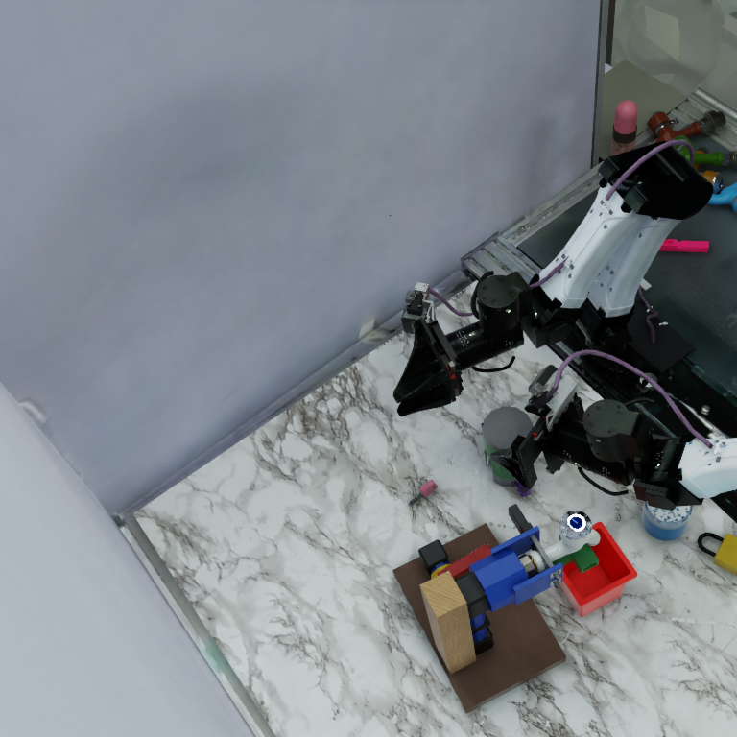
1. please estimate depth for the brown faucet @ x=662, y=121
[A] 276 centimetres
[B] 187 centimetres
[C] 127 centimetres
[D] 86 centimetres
B
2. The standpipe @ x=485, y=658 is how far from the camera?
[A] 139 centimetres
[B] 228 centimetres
A
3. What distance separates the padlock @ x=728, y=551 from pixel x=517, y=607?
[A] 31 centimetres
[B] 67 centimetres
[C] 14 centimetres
A
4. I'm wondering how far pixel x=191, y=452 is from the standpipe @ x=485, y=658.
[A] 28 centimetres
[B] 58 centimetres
B
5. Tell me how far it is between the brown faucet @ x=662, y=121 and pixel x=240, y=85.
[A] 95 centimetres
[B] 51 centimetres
A
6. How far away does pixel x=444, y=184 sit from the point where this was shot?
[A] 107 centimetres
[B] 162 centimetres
B
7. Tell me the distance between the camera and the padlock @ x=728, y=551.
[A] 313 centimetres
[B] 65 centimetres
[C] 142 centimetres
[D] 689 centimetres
C
